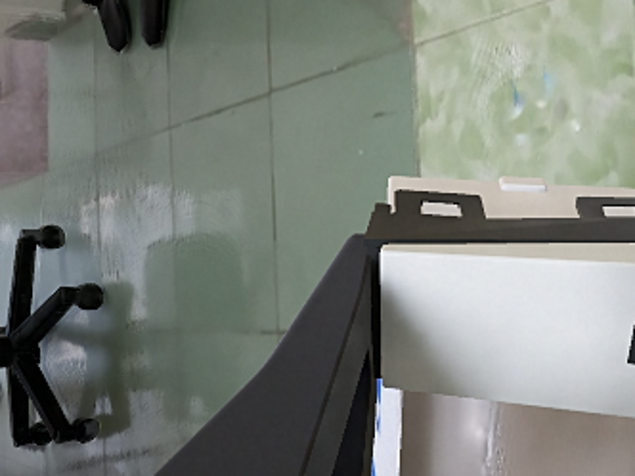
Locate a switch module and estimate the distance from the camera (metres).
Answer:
(580, 260), 0.118 metres

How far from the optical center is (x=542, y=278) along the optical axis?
119 mm

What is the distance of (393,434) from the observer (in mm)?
244

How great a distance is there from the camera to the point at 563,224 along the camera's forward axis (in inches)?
5.06

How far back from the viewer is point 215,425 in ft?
0.313

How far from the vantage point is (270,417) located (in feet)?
0.314

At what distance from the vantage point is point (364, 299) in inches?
4.72

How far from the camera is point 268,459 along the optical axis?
90 millimetres

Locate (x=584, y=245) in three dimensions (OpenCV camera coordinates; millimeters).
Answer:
(32, 1, 122)

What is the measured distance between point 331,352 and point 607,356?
37mm

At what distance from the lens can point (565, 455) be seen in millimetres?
283

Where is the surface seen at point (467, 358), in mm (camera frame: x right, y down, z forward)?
(18, 15, 125)
